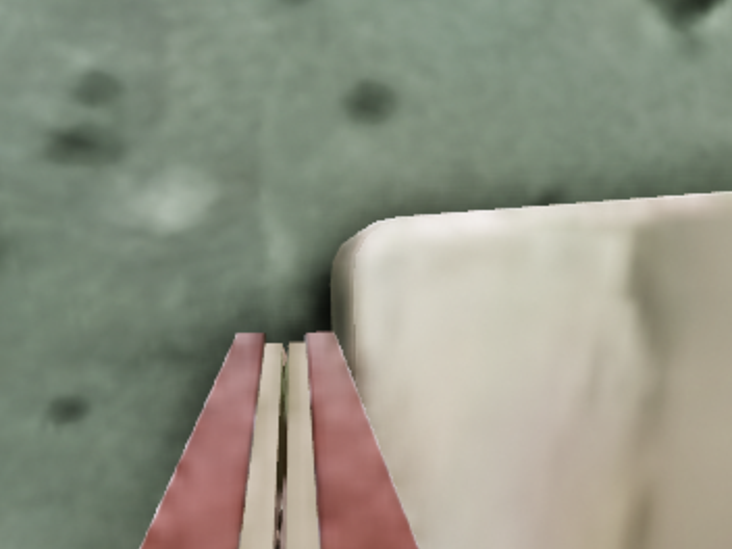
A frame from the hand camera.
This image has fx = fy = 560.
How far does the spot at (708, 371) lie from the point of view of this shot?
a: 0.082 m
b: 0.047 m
a
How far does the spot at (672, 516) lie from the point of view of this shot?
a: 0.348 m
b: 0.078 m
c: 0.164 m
b
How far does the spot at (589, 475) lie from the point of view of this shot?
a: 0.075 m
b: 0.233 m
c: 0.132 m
a
